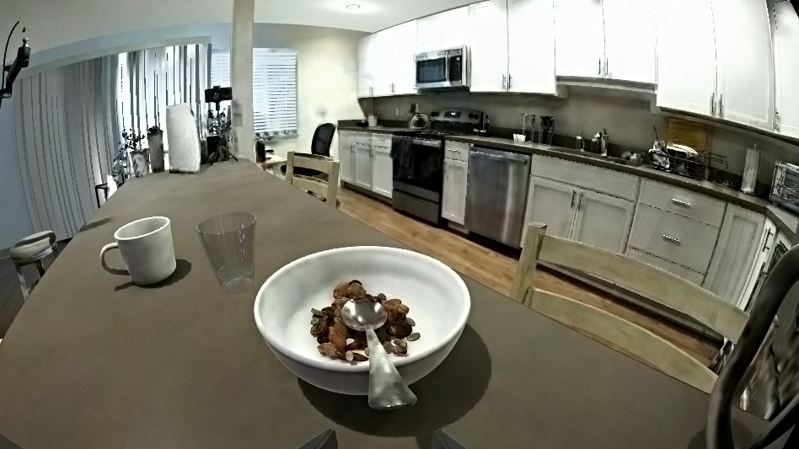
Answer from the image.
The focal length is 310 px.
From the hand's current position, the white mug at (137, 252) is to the left.
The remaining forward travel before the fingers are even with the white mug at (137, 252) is 22.0 cm.
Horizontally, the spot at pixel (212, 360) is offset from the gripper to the left.
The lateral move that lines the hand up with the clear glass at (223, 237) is 17.4 cm left.
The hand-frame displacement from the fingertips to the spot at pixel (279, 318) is 8.8 cm left, 4.7 cm down and 13.6 cm forward.
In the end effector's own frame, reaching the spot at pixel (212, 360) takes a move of 15.9 cm left, 9.2 cm down and 11.8 cm forward.
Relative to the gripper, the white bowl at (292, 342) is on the left.
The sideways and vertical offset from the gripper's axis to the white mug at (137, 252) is 32.4 cm left and 3.5 cm down.
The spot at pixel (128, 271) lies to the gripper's left.
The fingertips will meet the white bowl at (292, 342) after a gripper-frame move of 7.6 cm left, 6.2 cm down and 12.3 cm forward.
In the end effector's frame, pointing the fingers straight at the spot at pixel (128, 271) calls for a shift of 36.4 cm left and 6.9 cm down.
